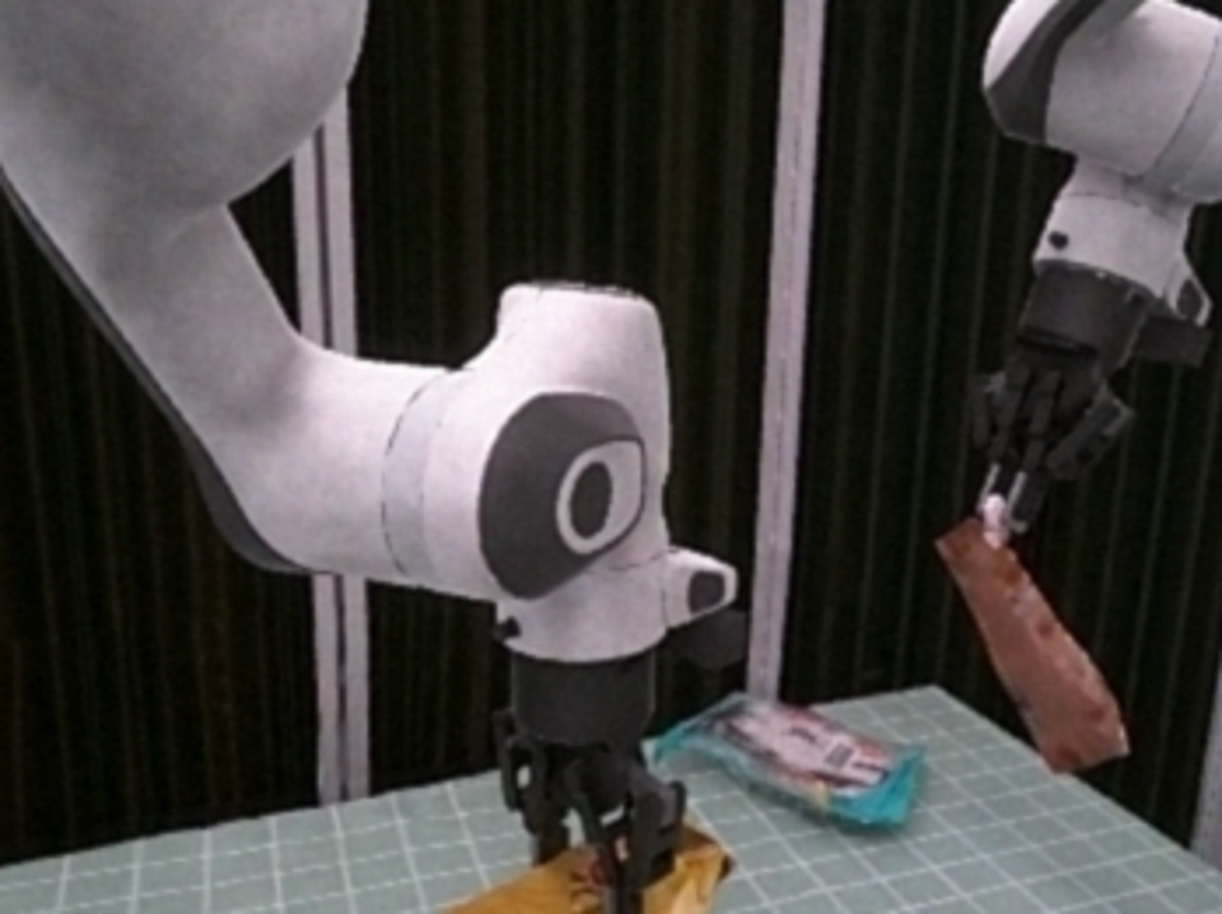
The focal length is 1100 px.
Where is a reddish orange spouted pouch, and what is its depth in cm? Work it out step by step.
Pixel: (1076, 705)
Edge pixels: (965, 522), (1097, 762)
Apparent span = √((1097 − 965)² + (762 − 522)²) = 274 px
Physical span ≈ 18.5 cm
Distance from the camera = focal length × physical span / apparent span = 1100 × 18.5 / 274 = 74.3 cm
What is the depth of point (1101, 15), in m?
0.57
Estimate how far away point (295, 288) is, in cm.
96.9
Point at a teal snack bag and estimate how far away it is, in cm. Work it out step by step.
Pixel: (754, 737)
Edge pixels: (682, 723), (911, 787)
Apparent span = √((911 − 682)² + (787 − 723)²) = 238 px
Physical span ≈ 20.8 cm
Distance from the camera = focal length × physical span / apparent span = 1100 × 20.8 / 238 = 96.1 cm
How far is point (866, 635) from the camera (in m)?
1.31
